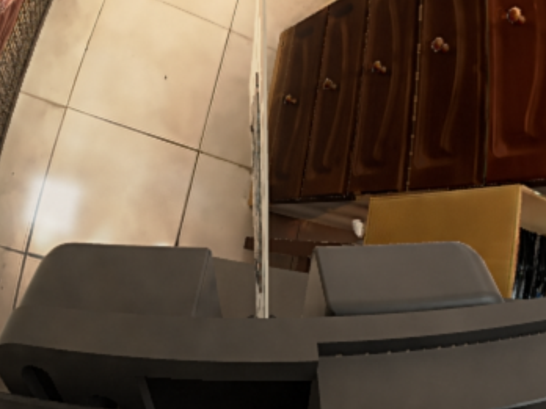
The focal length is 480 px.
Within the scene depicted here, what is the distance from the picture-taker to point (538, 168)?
1.799ft

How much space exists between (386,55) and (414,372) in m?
0.887

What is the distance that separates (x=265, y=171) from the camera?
12.9 centimetres

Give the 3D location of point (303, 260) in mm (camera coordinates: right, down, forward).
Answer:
(63, 117, 989)

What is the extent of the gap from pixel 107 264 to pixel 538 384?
45 millimetres

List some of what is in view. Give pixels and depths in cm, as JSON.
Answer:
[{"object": "dark wooden furniture", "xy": [444, 141], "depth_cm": 69.7}]

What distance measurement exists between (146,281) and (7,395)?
0.019m

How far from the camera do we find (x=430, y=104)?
73.6cm

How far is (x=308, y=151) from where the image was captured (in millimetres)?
1017

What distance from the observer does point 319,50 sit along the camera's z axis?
106.4 cm

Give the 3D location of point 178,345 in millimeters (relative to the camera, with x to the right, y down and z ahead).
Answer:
(-8, 12, 40)

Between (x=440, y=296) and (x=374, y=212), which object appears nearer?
(x=440, y=296)

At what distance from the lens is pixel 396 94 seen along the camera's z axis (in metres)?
0.812

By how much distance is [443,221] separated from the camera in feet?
2.134

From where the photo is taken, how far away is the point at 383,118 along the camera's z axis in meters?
0.830

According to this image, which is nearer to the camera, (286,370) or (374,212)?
(286,370)

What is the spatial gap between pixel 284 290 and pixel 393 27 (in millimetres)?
538
